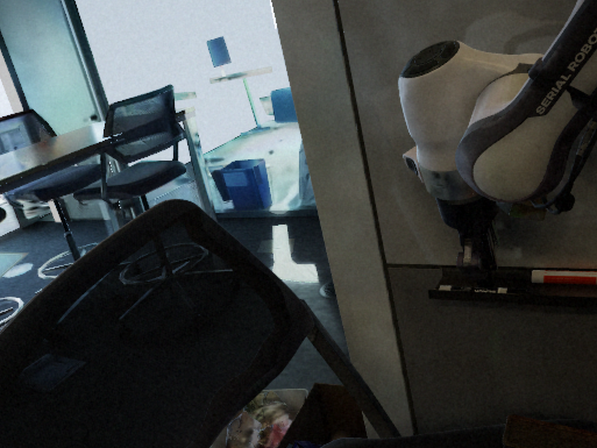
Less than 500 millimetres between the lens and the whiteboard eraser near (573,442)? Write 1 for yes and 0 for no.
0
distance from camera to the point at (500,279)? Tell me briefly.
868 millimetres, roughly.
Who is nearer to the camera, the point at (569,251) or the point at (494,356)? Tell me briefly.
The point at (569,251), it seems.
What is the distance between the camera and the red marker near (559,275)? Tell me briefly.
Close to 816 millimetres.
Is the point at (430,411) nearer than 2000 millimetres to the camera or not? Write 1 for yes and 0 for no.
1
